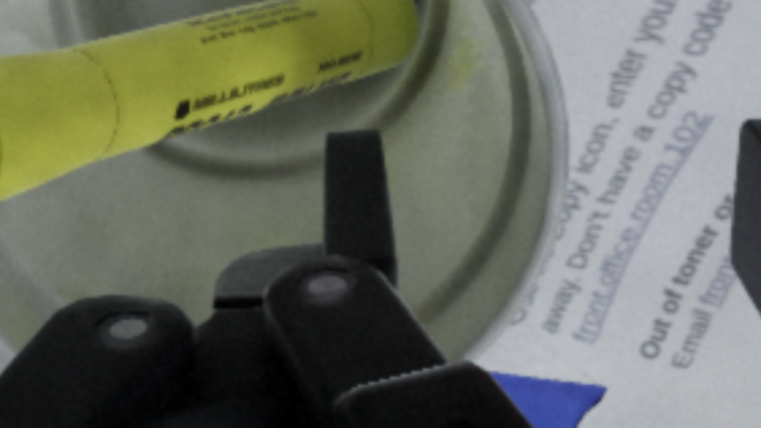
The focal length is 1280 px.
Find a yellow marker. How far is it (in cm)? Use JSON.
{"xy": [188, 96], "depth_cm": 18.6}
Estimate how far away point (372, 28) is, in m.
0.234
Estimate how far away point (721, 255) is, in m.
0.309
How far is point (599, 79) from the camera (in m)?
0.292
